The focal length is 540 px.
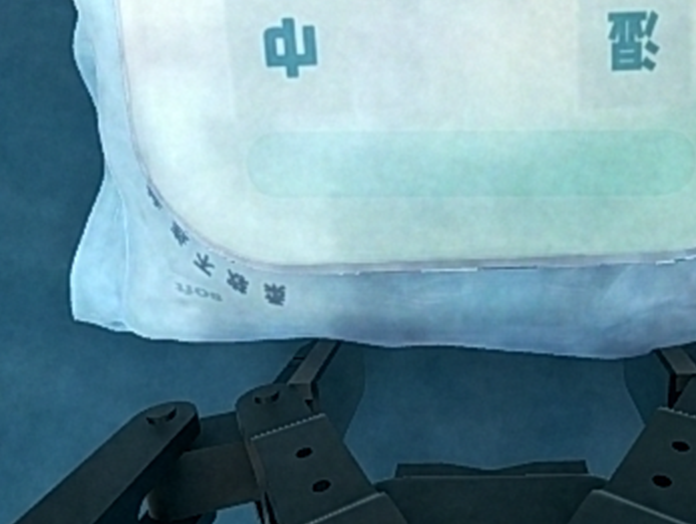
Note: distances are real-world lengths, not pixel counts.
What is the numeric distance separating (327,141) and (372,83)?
1.2 cm

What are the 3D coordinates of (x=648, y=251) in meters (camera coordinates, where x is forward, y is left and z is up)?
(0.084, -0.053, 0.002)

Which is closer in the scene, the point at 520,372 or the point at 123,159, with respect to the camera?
the point at 123,159

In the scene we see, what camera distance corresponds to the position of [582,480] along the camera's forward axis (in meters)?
0.076

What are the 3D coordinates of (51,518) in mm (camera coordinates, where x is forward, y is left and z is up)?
(91, 40, -37)

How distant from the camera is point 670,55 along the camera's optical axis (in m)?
0.077

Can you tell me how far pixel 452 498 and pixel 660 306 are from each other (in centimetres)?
5.7

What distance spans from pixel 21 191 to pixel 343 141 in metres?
0.145

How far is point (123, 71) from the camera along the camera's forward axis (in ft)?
0.336

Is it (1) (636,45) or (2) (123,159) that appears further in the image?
(2) (123,159)

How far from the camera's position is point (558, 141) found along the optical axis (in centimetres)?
8.4

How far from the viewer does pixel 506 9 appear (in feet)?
0.271

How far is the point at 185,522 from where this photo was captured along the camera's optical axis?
11.4cm

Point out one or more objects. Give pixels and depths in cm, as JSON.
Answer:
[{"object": "pale blue wipe pack", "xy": [396, 35], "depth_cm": 8.7}]

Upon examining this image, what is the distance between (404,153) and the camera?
9.0 centimetres

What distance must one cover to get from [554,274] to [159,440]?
0.077m

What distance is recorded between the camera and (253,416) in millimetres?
109

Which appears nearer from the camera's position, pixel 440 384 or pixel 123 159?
pixel 123 159
